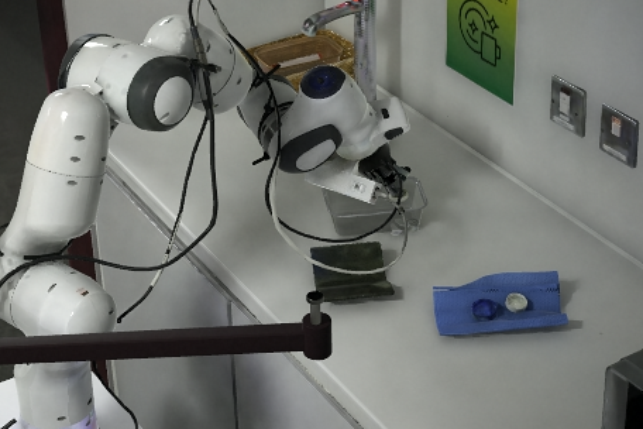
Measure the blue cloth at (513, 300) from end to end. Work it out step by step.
Actual size ≈ 19.6 cm
Edge pixels: (434, 308), (559, 296)
Size in the image = √((559 − 434)² + (308 − 296)²) = 126 px
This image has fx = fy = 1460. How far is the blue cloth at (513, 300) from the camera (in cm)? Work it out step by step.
Depth = focal length × actual size / size in the image = 1460 × 19.6 / 126 = 227.1 cm
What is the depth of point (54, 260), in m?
2.03
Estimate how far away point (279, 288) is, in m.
2.38
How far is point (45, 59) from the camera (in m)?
3.01
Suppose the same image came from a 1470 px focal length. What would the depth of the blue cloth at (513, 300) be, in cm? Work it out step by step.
Depth = focal length × actual size / size in the image = 1470 × 19.6 / 126 = 228.7 cm
